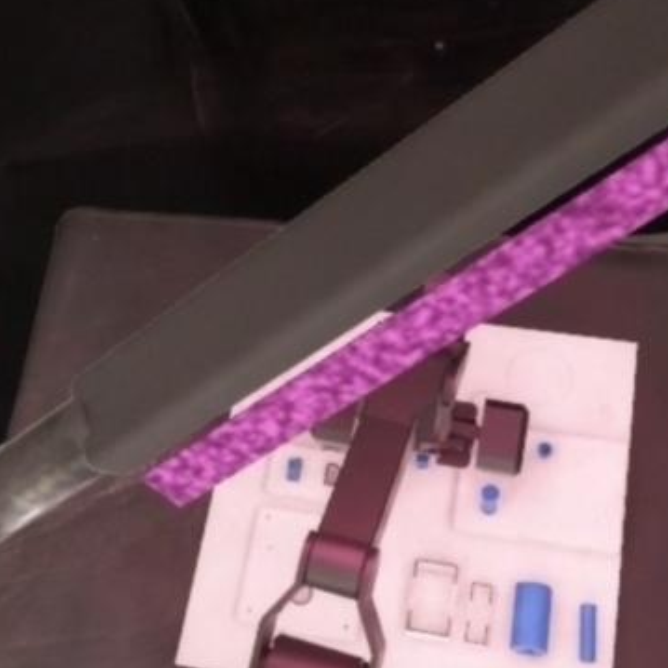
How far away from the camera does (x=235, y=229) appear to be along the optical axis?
147.1cm

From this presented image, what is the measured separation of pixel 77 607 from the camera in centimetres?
130.2

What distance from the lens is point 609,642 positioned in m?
1.25

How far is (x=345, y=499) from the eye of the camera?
3.134 feet

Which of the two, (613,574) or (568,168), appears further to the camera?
(613,574)

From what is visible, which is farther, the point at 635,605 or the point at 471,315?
the point at 635,605

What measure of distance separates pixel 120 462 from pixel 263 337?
0.11 m

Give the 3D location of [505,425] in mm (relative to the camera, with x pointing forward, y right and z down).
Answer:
(1201, 146, 78)

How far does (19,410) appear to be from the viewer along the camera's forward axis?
1.40 meters

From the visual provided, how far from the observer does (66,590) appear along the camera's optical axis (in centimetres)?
131.0

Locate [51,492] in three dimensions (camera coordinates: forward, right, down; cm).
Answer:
(71.2, -14.8, 8.3)

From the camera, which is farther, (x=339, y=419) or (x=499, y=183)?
(x=339, y=419)

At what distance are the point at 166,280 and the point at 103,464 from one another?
784mm

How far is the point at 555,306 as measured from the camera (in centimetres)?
140.8

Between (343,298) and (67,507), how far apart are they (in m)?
0.81

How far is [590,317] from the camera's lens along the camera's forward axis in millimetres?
1400

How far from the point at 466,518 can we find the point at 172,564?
282mm
